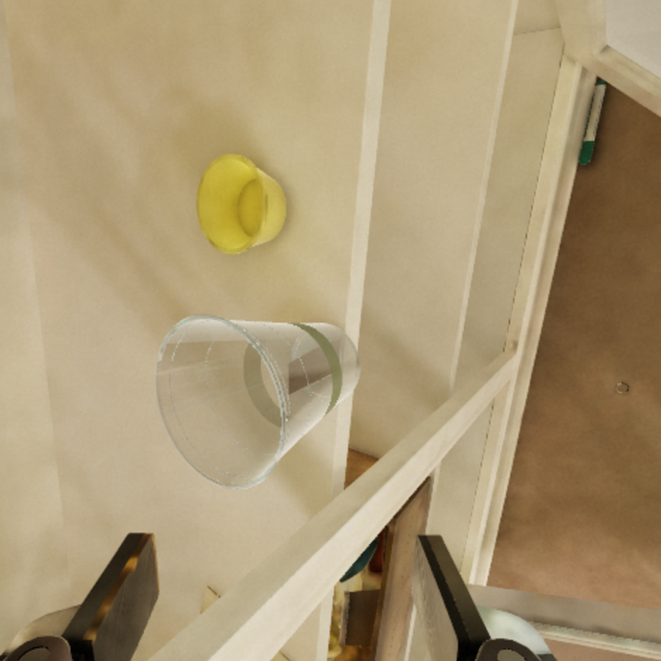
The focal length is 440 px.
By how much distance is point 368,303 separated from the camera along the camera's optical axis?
1.969 ft

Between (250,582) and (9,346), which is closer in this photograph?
(250,582)

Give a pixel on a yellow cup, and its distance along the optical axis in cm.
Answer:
(251, 200), 31.5 cm

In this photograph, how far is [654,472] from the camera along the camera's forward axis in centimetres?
81.5

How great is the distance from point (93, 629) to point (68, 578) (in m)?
0.653

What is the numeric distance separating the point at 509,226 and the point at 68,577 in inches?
34.58

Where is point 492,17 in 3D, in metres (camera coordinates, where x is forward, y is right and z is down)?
(0.490, 0.160, -0.310)

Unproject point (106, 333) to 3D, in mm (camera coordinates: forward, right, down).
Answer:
(437, -228, 5)

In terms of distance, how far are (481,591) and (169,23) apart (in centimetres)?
102.2

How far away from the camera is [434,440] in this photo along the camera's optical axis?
438 millimetres

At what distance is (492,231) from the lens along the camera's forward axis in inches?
31.98

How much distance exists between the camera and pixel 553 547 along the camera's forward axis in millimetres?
914

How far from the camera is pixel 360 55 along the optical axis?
10.53 inches

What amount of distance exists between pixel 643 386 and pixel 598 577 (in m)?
0.400

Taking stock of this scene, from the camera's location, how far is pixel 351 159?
0.911 ft

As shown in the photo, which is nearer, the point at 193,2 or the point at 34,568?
the point at 193,2

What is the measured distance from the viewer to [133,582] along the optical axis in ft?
0.337

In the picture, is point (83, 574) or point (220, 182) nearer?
point (220, 182)

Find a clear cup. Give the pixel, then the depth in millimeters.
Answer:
[230,427], 262 millimeters
